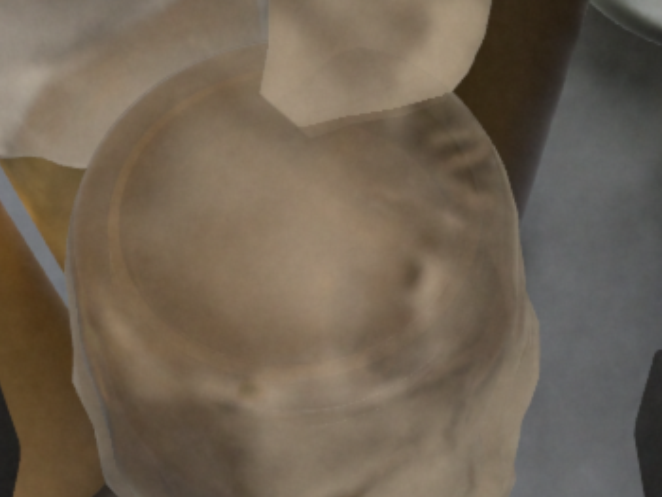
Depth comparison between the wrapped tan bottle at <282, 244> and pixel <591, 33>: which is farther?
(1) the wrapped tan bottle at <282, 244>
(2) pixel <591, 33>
(2) pixel <591, 33>

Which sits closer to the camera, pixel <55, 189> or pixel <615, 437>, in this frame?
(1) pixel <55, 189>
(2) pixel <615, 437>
(1) pixel <55, 189>

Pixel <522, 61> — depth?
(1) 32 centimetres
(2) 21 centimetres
(2) 21 centimetres

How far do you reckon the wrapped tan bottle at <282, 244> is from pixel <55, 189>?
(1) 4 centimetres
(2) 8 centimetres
(2) 8 centimetres

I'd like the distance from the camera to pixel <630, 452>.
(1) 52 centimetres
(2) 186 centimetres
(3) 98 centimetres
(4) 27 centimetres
(4) 27 centimetres

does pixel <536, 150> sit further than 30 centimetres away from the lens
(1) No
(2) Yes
(1) No

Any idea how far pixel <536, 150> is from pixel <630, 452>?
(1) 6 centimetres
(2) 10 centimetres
(2) 10 centimetres

